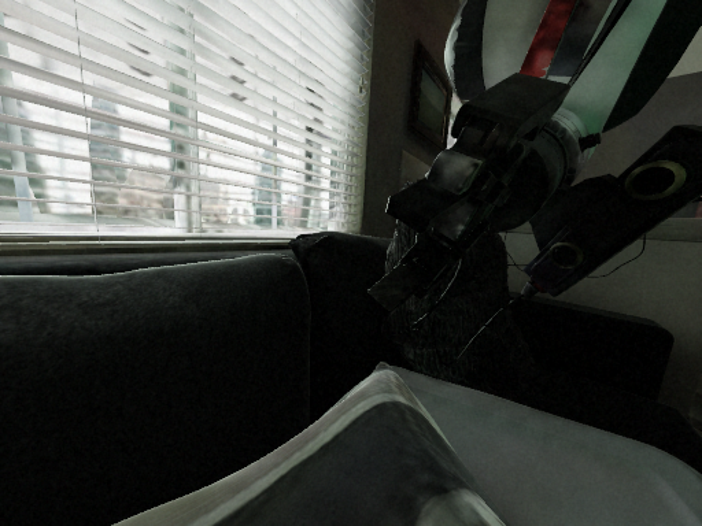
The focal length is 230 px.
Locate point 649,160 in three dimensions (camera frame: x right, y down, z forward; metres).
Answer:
(0.180, -0.062, 0.136)

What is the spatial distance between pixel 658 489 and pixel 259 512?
1.416ft

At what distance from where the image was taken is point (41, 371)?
0.206 m

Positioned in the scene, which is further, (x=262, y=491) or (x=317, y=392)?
(x=317, y=392)

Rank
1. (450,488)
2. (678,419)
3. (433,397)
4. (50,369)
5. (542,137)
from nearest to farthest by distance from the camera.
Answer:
(450,488) → (542,137) → (50,369) → (433,397) → (678,419)

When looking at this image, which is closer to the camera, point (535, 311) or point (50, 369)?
point (50, 369)

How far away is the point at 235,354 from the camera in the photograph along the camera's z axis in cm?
31.5

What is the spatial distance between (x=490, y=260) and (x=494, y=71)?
35.6cm

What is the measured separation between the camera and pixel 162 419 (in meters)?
0.247

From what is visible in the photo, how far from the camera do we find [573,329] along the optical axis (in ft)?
2.287

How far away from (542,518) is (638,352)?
714mm

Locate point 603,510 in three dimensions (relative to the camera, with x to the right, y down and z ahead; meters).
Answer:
(0.261, 0.255, 0.233)

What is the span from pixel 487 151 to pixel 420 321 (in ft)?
0.576

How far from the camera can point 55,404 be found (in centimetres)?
20.4

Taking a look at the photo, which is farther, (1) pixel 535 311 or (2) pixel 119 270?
(1) pixel 535 311

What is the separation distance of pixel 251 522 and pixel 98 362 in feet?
0.843

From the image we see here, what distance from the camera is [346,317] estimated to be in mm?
505

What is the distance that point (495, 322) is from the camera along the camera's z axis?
43.0 centimetres

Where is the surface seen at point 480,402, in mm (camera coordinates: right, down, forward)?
(206, 221, 360)

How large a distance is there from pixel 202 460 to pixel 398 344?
1.118ft

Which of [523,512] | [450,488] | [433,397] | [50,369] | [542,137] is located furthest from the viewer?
[433,397]

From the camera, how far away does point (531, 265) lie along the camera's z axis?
0.216m

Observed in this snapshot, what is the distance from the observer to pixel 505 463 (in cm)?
27.7
